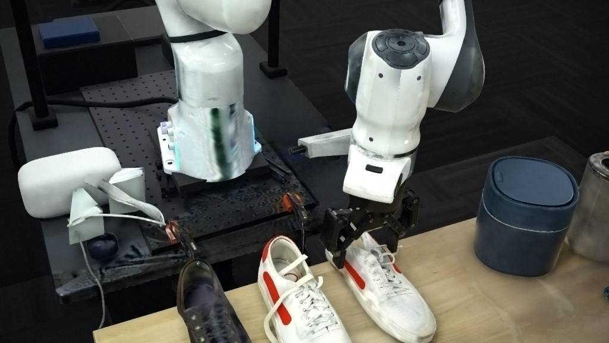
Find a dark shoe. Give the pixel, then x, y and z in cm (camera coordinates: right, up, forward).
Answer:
(197, 308), at (-14.0, -17.8, 86.3)

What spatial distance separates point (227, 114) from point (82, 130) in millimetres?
417

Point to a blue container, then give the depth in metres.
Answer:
[494,245], 1.022 metres

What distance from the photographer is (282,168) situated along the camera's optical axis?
1.226 m

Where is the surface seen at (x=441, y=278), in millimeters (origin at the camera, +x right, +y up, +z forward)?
(213, -166, 1030)

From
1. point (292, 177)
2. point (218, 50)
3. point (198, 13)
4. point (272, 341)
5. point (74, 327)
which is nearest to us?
point (272, 341)

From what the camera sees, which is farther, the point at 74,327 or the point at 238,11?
the point at 74,327

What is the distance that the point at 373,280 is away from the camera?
3.075 ft

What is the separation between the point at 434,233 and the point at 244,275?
47.67 inches

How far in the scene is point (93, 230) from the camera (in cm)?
104.3

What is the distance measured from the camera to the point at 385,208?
88.4 cm

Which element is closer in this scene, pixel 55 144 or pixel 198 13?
pixel 198 13

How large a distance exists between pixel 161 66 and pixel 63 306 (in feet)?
3.010

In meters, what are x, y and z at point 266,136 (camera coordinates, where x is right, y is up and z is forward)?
(-0.079, 0.074, 1.383)

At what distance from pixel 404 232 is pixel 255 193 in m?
0.334

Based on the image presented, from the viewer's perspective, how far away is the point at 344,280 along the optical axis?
1013mm

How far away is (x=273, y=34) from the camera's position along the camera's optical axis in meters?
1.544

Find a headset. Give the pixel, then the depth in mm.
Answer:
[69, 181], 1105 mm

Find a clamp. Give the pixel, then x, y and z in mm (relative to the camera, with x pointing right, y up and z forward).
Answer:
[195, 252], at (-169, -126, 1027)

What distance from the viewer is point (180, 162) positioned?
1.167 meters

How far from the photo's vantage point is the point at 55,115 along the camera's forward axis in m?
1.380
